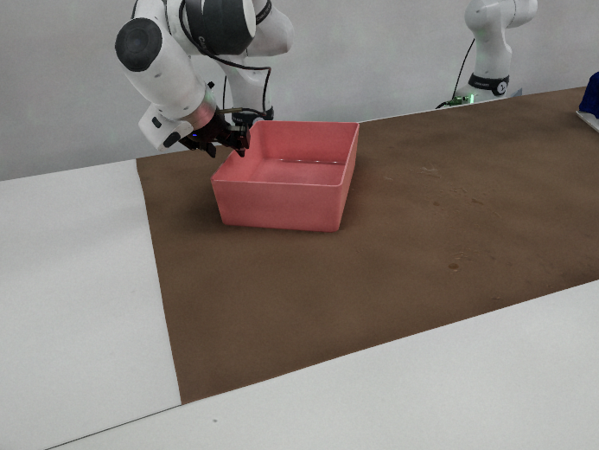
The pink box at (315, 193) appears at a camera distance of 86.1 cm.
A string stretched from the surface at (248, 421) to the surface at (525, 125) would measure 112.0 cm.
The estimated depth of the surface at (451, 63) from the camera is 205.7 cm.
Comparing the surface at (209, 13) and the surface at (525, 125), the smaller distance from the camera belongs to the surface at (209, 13).
